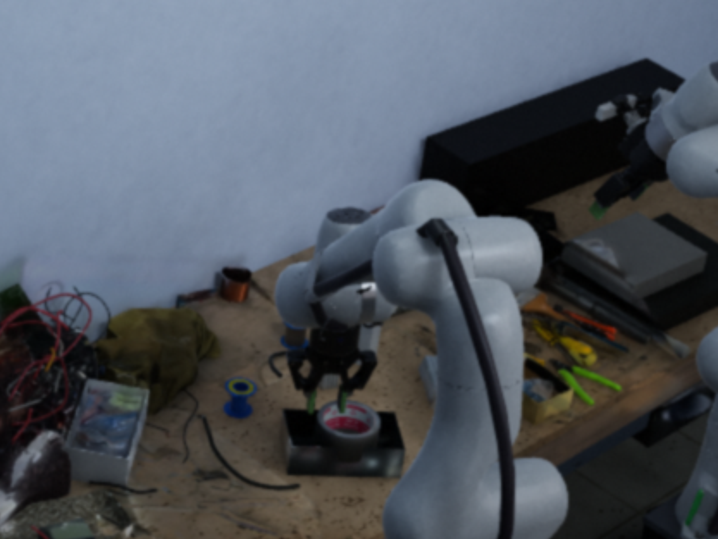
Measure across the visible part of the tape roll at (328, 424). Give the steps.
Actual span ≈ 9.9 cm
Edge pixels: (315, 426), (378, 436)
Span in pixels = √((378 − 315)² + (436 − 426)²) = 64 px
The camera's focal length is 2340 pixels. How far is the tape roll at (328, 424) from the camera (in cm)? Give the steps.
Distance from the camera = focal length × actual span ÷ span in pixels = 2340 × 9.9 ÷ 64 = 362.0 cm
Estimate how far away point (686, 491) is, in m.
3.622
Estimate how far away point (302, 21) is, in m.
3.887
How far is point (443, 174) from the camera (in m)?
4.276
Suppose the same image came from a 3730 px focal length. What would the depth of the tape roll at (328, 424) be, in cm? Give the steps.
Distance from the camera = focal length × actual span ÷ span in pixels = 3730 × 9.9 ÷ 64 = 577.0 cm
